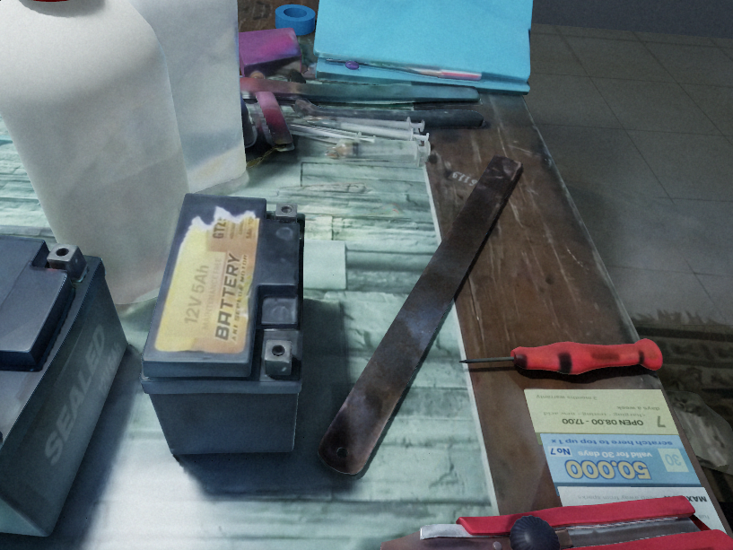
[request] Is the red utility knife @ <644, 547> nearer to the point the photo was taken from than the dark flat metal bar @ <423, 312>? (yes/no)
[reply] Yes.
[request] I'd like to know the distance between the dark flat metal bar @ <423, 312> and the spot at pixel <472, 126>. I need it in cm. Reply in plain English.
[reply] They're about 25.3cm apart.
[request] Say which is nearer to the lens: the dark grey battery @ <234, 271> or the blue tape roll @ <300, 14>. Reply in plain English.
[reply] The dark grey battery is in front.
[request] Find which of the spot at pixel <472, 126> and the spot at pixel <236, 124> lies farther from the camera. Reply in plain English.
[reply] The spot at pixel <472, 126> lies farther out.
[request] quick q: the spot at pixel <266, 78> farther from cam than the spot at pixel <43, 273>? (yes/no)
[reply] Yes.
[request] Could you check which is nearer to the camera, the spot at pixel <441, 109> or the spot at pixel <262, 243>? Reply in plain English.
[reply] I'd say the spot at pixel <262, 243>.
